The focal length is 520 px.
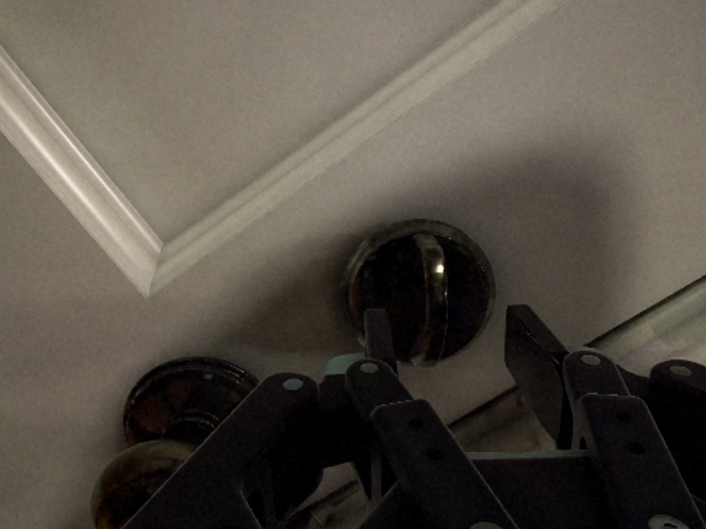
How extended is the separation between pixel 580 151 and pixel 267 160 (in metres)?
0.123

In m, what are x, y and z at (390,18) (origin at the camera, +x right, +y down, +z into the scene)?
(0.014, -0.094, 0.197)

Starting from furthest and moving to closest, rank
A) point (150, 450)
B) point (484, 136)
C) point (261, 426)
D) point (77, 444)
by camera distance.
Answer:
point (77, 444) → point (484, 136) → point (150, 450) → point (261, 426)

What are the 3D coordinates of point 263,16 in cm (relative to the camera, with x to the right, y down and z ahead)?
(-3.4, -9.5, 19.7)

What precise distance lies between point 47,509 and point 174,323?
117 millimetres

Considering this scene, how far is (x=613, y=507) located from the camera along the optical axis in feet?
0.255

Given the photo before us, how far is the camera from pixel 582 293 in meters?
0.211

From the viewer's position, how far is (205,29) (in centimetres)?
19.9

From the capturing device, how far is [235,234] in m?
0.207

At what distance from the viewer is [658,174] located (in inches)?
7.76

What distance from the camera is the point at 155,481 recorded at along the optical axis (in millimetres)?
167

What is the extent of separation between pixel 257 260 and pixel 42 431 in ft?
0.420

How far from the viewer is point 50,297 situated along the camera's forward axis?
0.214 meters

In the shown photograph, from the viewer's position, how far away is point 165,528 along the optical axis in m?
0.080

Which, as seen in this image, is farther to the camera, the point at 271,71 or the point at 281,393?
the point at 271,71

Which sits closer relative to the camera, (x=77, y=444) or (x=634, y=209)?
(x=634, y=209)

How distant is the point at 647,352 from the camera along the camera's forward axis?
21.1 cm

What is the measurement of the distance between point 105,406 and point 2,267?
2.83 inches

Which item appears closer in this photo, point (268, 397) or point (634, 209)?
point (268, 397)

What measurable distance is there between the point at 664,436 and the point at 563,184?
0.353 feet

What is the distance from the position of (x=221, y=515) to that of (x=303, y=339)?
13.6cm

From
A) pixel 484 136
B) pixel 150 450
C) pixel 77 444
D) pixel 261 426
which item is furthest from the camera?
pixel 77 444

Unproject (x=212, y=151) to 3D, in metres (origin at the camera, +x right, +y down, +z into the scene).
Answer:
(-0.058, -0.046, 0.212)
